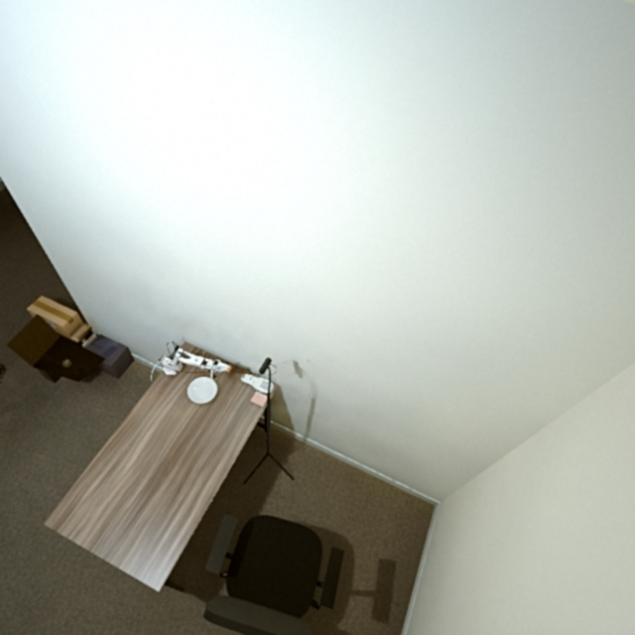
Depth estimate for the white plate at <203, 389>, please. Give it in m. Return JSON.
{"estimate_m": 2.57}
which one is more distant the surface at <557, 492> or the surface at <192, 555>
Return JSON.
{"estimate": "surface at <192, 555>"}
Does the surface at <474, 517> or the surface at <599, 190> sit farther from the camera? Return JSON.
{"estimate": "surface at <474, 517>"}
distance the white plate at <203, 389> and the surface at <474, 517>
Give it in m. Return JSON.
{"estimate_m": 1.67}
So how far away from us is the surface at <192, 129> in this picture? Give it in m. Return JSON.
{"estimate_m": 1.46}
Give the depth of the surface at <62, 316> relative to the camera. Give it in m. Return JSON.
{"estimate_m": 3.18}
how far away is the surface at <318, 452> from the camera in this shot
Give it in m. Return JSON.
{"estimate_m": 3.16}
